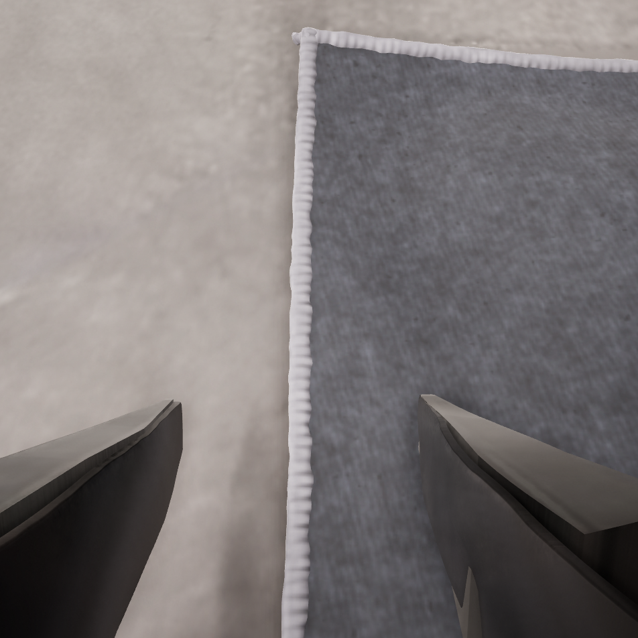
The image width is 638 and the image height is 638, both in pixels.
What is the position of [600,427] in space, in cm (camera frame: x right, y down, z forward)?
(5.9, 2.3, 12.4)

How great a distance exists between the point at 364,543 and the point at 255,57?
145 mm

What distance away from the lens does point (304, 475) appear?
0.123 metres

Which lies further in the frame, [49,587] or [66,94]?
[66,94]

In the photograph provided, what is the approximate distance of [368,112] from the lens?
0.165m

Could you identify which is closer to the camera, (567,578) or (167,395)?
(567,578)

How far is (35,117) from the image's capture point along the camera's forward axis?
17.5 cm

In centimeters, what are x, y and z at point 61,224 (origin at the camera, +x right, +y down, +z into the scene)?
(-6.8, -2.5, 15.7)

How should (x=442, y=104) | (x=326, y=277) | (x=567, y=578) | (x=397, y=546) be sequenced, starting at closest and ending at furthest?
(x=567, y=578)
(x=397, y=546)
(x=326, y=277)
(x=442, y=104)

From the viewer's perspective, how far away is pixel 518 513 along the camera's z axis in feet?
0.194

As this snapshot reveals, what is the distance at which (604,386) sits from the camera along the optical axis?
0.128m

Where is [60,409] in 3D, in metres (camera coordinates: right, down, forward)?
(-0.059, 0.021, 0.135)

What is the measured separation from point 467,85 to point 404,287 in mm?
69

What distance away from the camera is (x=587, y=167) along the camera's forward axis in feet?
0.506

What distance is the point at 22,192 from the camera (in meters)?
0.162

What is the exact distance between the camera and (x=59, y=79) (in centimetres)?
18.1

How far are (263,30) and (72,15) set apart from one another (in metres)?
0.064

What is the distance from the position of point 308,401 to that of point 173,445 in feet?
0.124

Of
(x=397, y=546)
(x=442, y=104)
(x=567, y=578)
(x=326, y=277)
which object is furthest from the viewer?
(x=442, y=104)

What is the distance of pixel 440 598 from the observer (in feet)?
0.373

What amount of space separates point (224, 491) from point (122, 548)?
0.156 ft

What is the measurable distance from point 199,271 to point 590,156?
0.106 m

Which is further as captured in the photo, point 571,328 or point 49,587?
point 571,328
